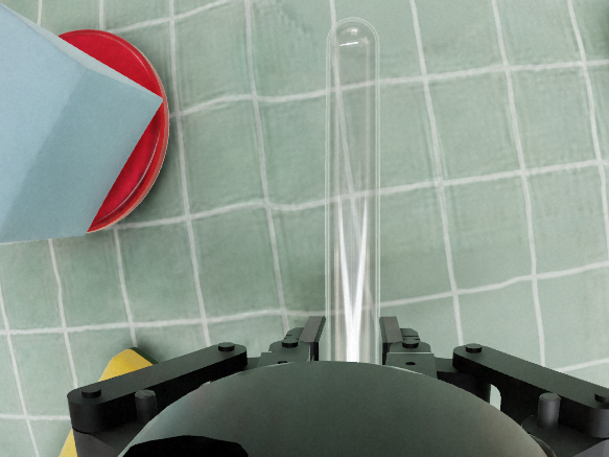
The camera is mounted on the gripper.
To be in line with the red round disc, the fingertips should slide 87 mm left.
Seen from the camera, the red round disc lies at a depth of 223 mm.
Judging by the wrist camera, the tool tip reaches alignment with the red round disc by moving up.
